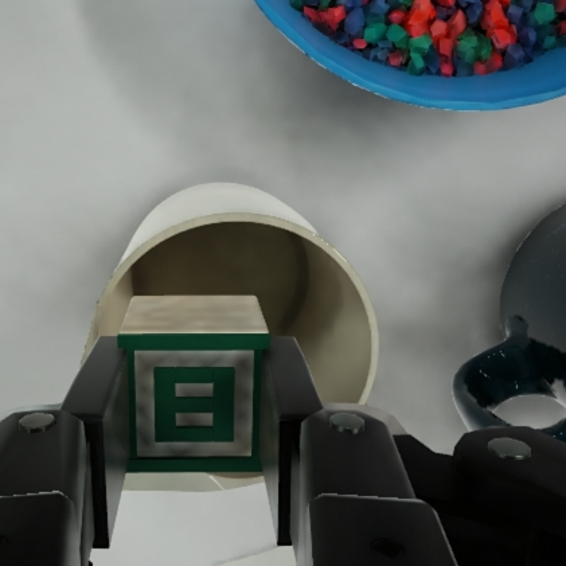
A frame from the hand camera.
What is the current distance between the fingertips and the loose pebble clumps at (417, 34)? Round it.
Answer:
Looks like 6 in.
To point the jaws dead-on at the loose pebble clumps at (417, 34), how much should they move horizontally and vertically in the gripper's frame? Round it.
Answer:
Shift 3 in to the right and 3 in up.
